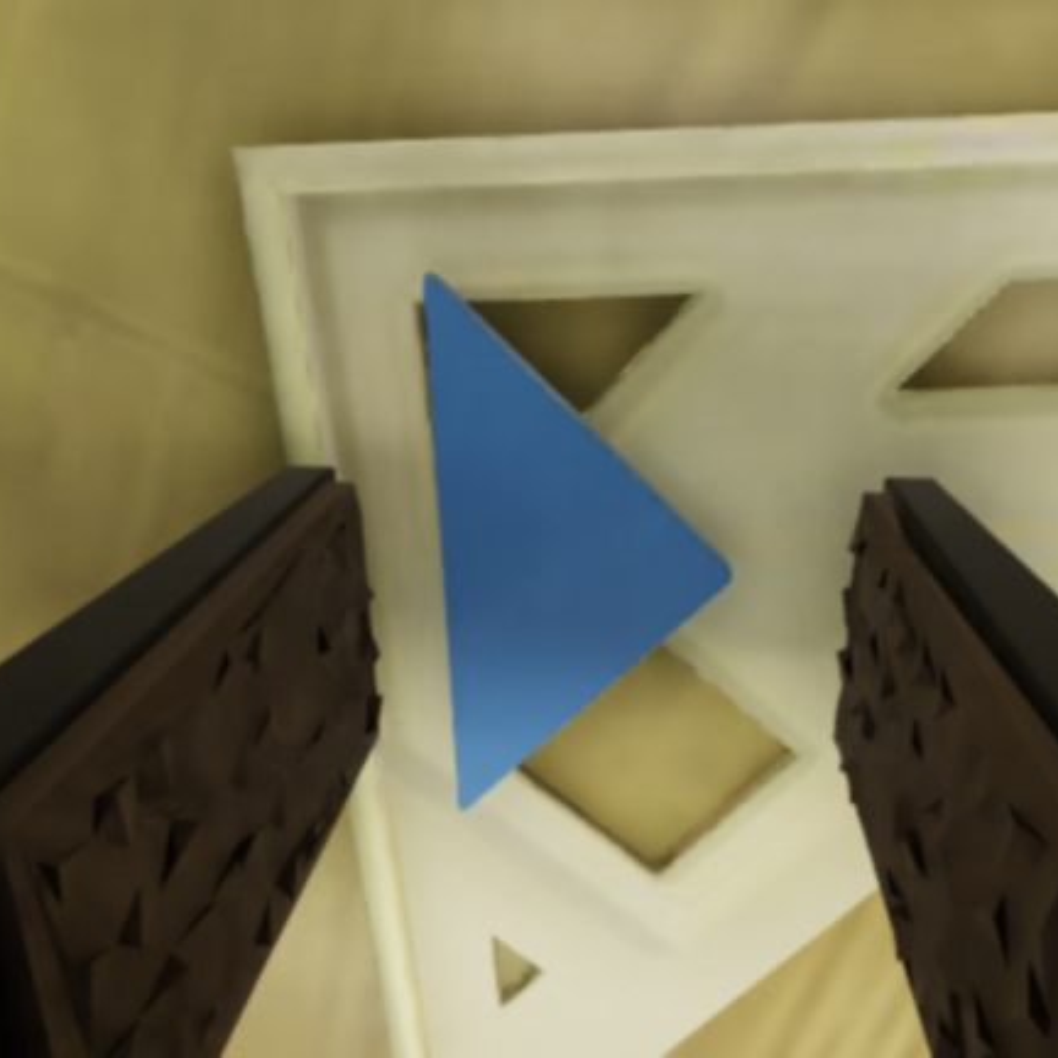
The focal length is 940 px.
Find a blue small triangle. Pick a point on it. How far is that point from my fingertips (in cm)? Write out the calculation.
Where the fingertips would meet: pixel (607, 618), depth ≈ 8.2 cm
Blue small triangle: pixel (522, 495), depth ≈ 9.1 cm
Forward = object depth − fingertip depth = 9.1 − 8.2 = 0.9 cm
Right of the fingertips ≈ -0.8 cm
Down from the fingertips ≈ -1.1 cm
Straight-line distance = √(forward² + right² + down²) = √(0.9² + (-0.8)² + (-1.1)²) = 1.6 cm
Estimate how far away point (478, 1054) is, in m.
0.121
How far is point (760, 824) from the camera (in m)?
0.107
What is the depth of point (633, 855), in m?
0.110
